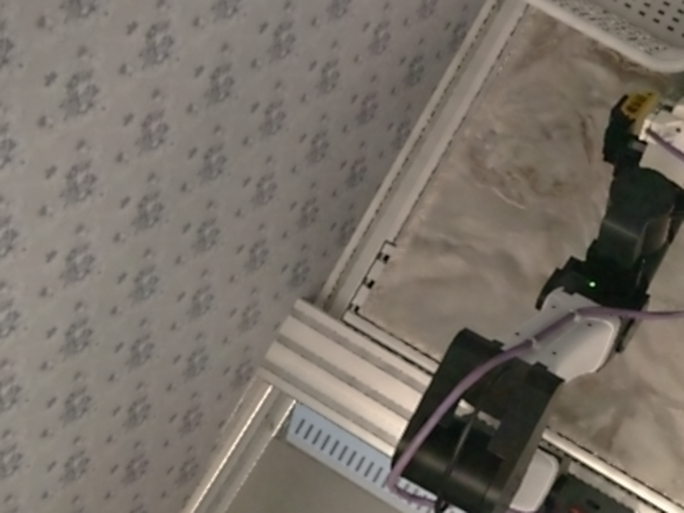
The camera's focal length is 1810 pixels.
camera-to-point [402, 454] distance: 1.36 meters
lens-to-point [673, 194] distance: 1.53 meters
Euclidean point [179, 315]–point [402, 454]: 0.33 meters
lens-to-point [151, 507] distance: 1.79 meters
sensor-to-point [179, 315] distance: 1.61 meters
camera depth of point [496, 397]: 1.39 meters
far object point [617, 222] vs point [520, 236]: point [520, 236]
